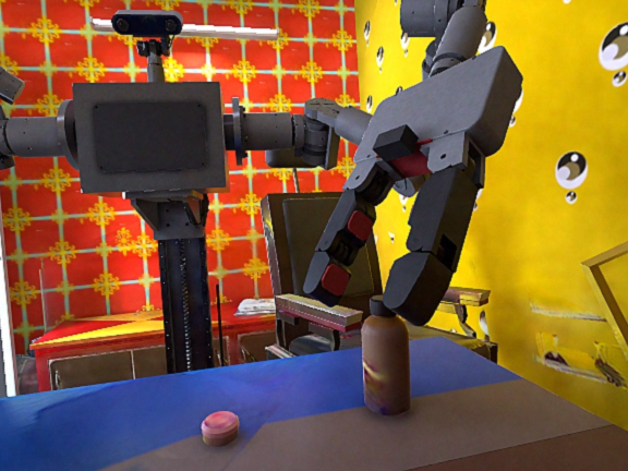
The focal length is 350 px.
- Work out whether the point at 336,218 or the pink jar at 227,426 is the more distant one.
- The point at 336,218
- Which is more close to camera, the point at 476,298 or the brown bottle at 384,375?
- The brown bottle at 384,375
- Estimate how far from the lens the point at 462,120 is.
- 35.7cm
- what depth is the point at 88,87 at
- 74.3cm
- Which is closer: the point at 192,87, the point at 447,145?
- The point at 447,145
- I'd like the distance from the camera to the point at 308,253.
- 131.4cm
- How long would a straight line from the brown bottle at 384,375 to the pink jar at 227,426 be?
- 16.3cm
